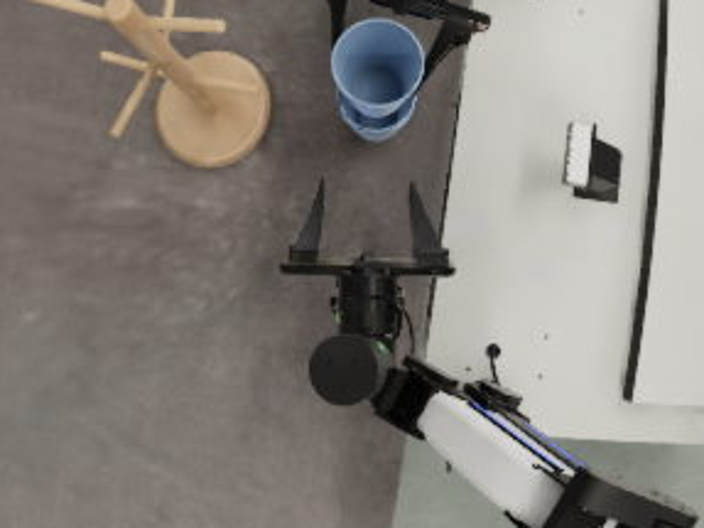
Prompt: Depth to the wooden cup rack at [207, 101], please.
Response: It's about 73.9 centimeters away.

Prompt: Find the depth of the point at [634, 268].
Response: The depth is 78.4 centimeters.

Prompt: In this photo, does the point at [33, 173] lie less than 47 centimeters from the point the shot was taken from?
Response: no

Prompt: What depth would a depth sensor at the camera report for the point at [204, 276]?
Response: Estimated at 79.9 centimeters.

